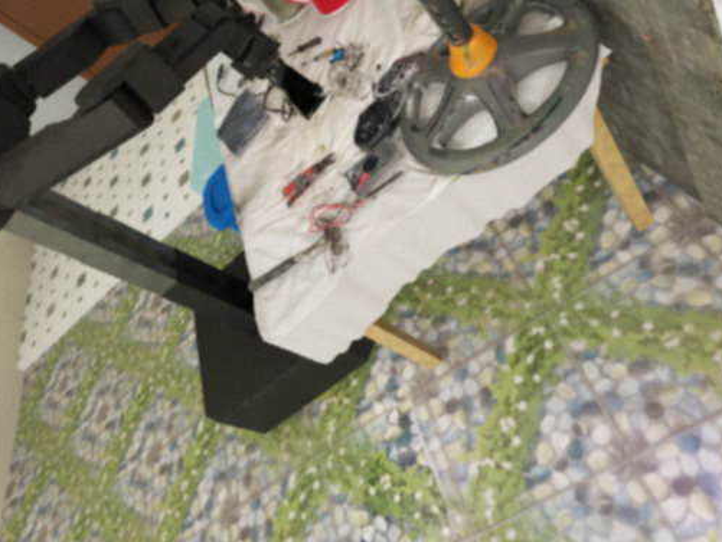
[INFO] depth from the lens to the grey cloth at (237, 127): 5 feet.
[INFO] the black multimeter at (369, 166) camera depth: 4 feet.
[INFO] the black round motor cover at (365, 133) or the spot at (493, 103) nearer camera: The spot at (493, 103).
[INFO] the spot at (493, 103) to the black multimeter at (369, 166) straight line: 1 foot.
